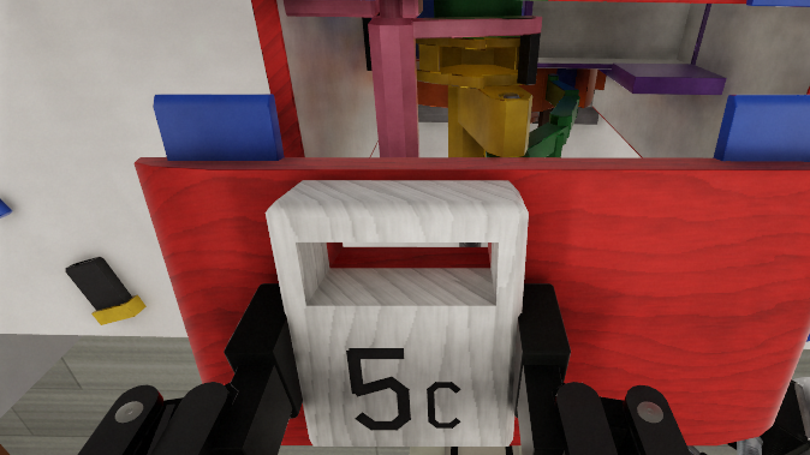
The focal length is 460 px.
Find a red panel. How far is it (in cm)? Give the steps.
Position in the image: (727, 286)
Endpoints: (504, 157), (504, 446)
Size in the image = 446 - 157 = 289 px
Physical size ≈ 5.7 cm
Distance = focal length · physical size / size in the image = 460 · 5.7 / 289 = 9.1 cm
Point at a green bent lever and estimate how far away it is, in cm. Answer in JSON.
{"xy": [561, 117], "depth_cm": 17.3}
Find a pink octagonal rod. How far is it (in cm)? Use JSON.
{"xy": [398, 46], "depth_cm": 12.3}
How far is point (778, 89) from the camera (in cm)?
13.6
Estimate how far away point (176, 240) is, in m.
0.09
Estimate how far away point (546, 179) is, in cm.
8.6
